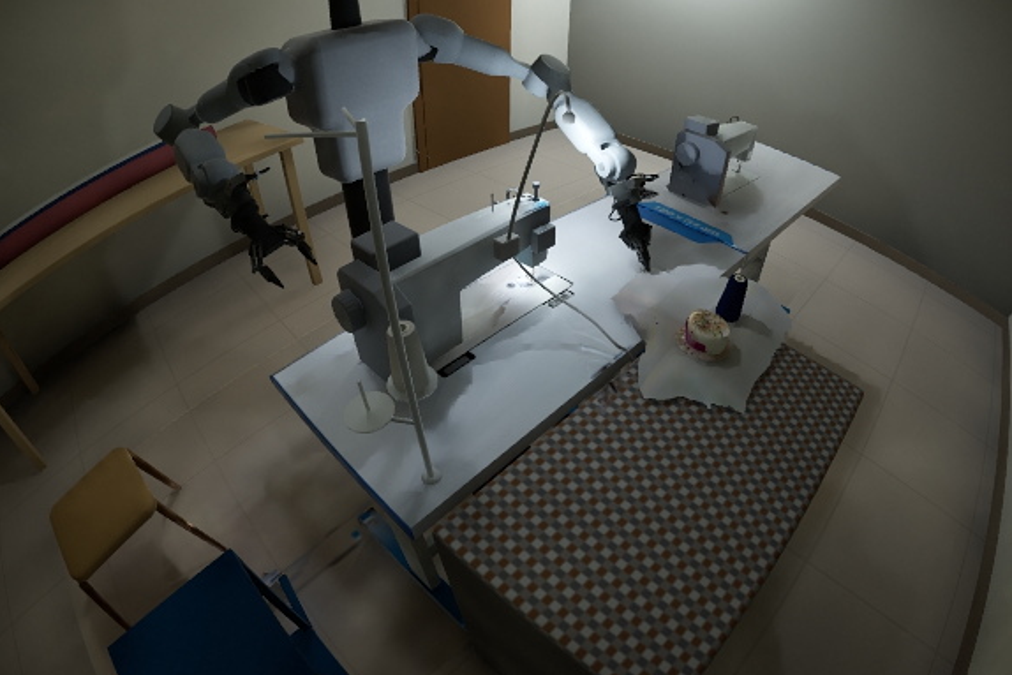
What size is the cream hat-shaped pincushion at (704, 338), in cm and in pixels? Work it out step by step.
Physical span ≈ 10.0 cm
Endpoints: (695, 357), (716, 315)
Apparent span = √((716 - 695)² + (357 - 315)²) = 47 px
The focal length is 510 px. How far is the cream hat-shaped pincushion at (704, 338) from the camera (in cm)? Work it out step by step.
Distance from the camera = focal length × physical span / apparent span = 510 × 10.0 / 47 = 108.5 cm
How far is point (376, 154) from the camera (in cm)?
110.2
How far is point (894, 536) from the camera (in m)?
1.627
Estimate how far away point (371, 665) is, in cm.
128.5
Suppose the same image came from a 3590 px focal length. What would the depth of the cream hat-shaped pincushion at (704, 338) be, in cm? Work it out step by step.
Distance from the camera = focal length × physical span / apparent span = 3590 × 10.0 / 47 = 763.8 cm
